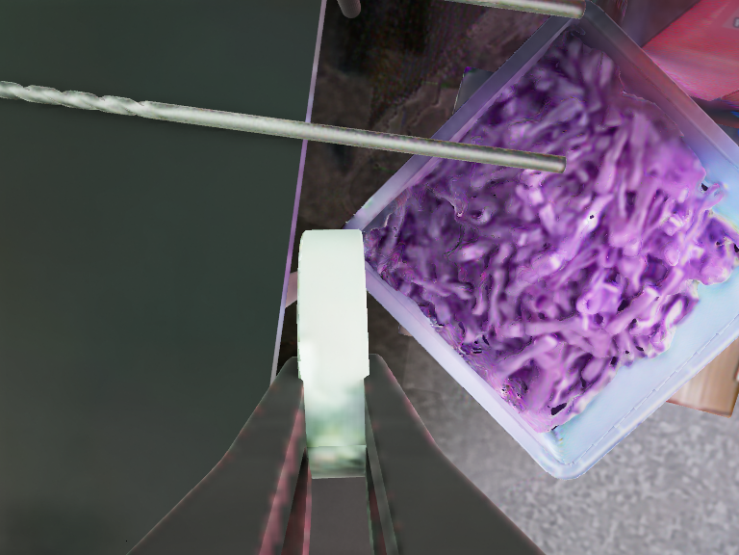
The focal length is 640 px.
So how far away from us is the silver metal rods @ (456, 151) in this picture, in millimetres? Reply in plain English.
Roughly 193 millimeters.
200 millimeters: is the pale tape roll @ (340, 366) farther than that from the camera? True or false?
False
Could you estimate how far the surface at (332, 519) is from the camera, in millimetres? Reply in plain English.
Close to 742 millimeters.
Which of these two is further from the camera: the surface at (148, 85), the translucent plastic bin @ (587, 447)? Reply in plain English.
That would be the translucent plastic bin @ (587, 447).
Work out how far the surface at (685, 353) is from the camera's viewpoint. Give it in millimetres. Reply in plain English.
It's 543 millimeters away.
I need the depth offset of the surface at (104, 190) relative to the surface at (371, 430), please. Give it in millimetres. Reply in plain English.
The surface at (104, 190) sits 125 millimeters further back.
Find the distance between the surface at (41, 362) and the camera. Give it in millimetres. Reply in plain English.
I'd say 215 millimeters.
